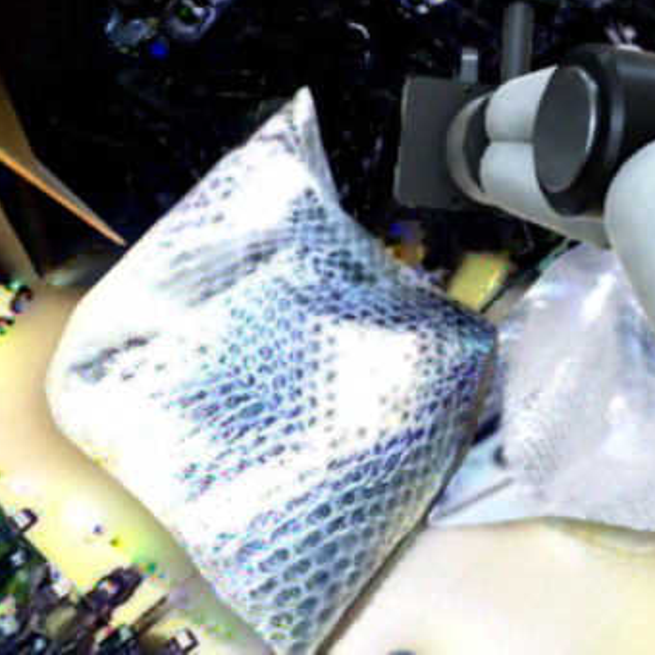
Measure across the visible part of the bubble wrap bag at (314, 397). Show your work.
Real span ≈ 21.9 cm
Edge pixels: (153, 225), (423, 514)
Apparent span = sqrt((423 - 153)^2 + (514 - 225)^2) = 396 px
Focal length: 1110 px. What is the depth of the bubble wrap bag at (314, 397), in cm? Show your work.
Distance from the camera = focal length * real span / apparent span = 1110 * 21.9 / 396 = 61.4 cm
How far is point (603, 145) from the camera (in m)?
0.384
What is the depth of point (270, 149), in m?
0.637
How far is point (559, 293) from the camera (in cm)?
63.9
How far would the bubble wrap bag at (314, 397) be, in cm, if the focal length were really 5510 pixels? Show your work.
Distance from the camera = focal length * real span / apparent span = 5510 * 21.9 / 396 = 304.7 cm
